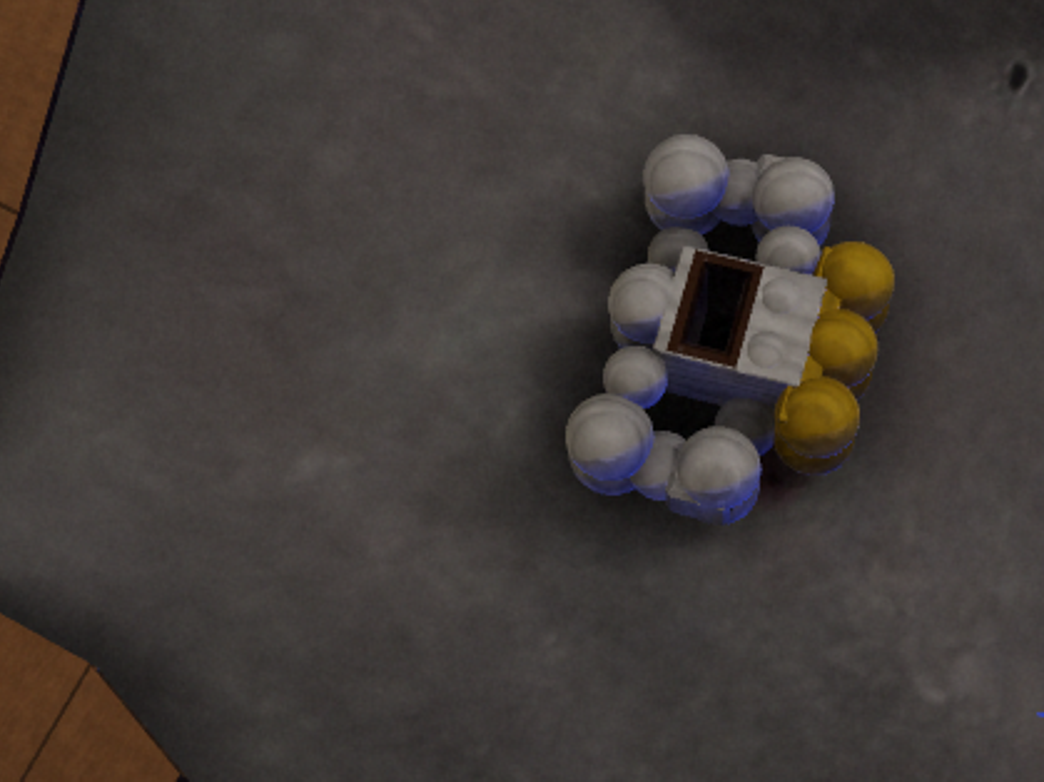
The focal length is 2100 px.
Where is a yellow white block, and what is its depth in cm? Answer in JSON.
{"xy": [801, 372], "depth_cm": 35.1}
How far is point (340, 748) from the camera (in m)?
0.37
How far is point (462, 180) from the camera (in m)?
0.40
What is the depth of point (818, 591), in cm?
36.2
